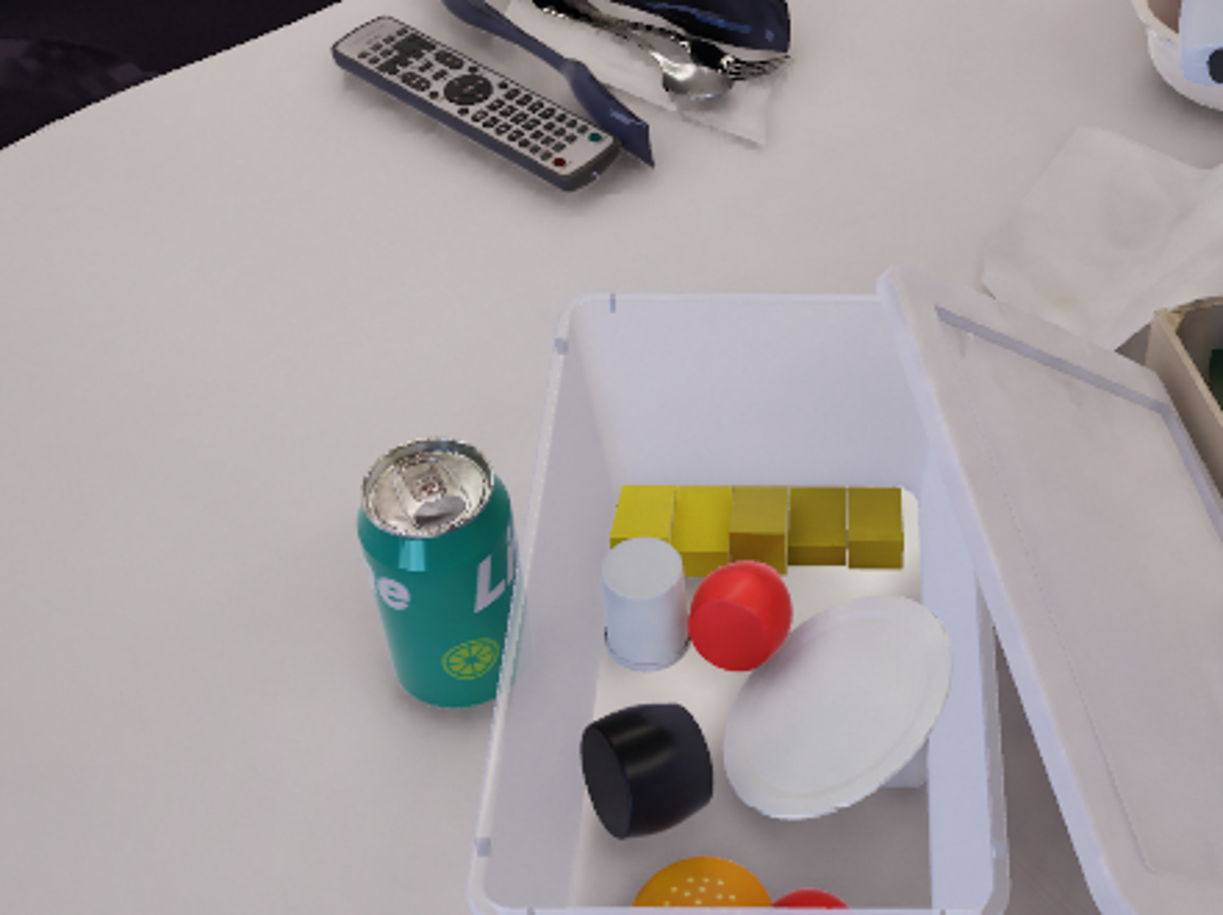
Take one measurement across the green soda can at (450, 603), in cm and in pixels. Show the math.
Actual span ≈ 12.5 cm
Edge pixels: (418, 438), (471, 706)
Span in pixels = √((471 − 418)² + (706 − 438)²) = 273 px
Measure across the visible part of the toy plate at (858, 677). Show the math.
Actual span ≈ 11.3 cm
Edge pixels: (746, 801), (934, 613)
Span in pixels = √((934 − 746)² + (801 − 613)²) = 266 px
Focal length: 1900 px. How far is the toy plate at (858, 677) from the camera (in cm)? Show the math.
Depth = focal length × actual span ÷ span in pixels = 1900 × 11.3 ÷ 266 = 80.7 cm
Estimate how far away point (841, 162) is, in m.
1.14
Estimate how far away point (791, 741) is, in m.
0.82
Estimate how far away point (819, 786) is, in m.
0.79
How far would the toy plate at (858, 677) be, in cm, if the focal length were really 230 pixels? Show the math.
Depth = focal length × actual span ÷ span in pixels = 230 × 11.3 ÷ 266 = 9.8 cm
